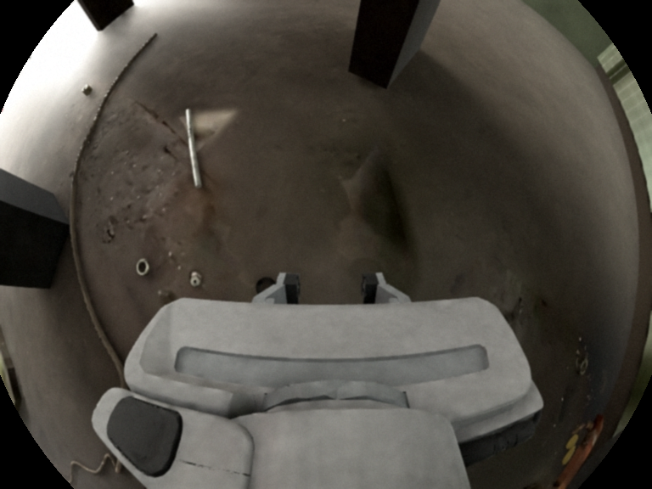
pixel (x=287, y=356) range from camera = 4 inches
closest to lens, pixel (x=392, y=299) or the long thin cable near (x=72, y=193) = Pixel (x=392, y=299)
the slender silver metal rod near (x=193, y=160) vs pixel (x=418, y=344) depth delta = 7 inches
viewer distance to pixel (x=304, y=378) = 3 inches
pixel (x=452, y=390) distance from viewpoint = 3 inches
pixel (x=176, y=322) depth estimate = 4 inches
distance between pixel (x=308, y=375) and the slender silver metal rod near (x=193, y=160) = 12 inches
